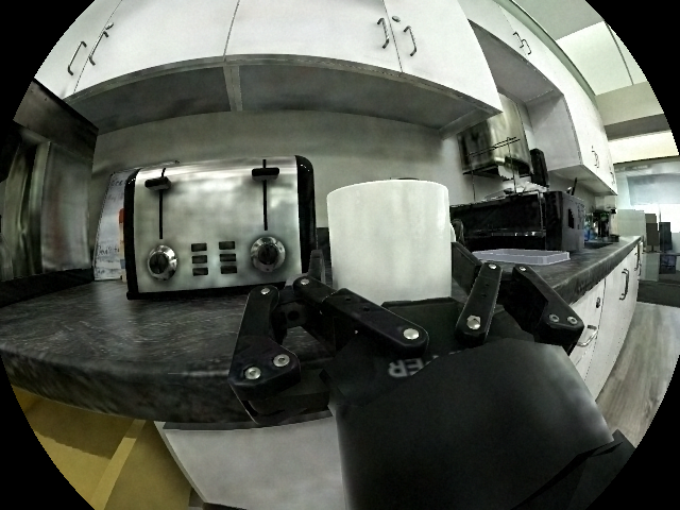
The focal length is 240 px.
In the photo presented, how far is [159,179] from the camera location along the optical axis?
22.2cm

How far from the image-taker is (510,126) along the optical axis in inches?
29.81

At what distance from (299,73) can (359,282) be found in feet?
2.059

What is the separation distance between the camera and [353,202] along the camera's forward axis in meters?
0.123

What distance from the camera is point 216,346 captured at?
0.133 m

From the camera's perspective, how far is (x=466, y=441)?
0.027m

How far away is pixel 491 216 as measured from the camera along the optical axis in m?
0.635

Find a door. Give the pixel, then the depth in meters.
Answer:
(510,40), 0.636 meters

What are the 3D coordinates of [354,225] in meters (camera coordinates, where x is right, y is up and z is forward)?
(0.007, 0.015, 0.124)

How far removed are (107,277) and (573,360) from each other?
3.592 feet

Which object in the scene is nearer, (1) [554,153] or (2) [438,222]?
(2) [438,222]

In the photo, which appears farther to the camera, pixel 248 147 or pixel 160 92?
pixel 248 147

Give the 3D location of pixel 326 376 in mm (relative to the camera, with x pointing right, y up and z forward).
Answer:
(-4, -38, 70)

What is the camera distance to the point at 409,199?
0.114m

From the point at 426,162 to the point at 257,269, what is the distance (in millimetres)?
812

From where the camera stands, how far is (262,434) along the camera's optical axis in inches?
4.83

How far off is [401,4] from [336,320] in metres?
0.892

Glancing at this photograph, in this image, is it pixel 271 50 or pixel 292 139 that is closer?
pixel 271 50
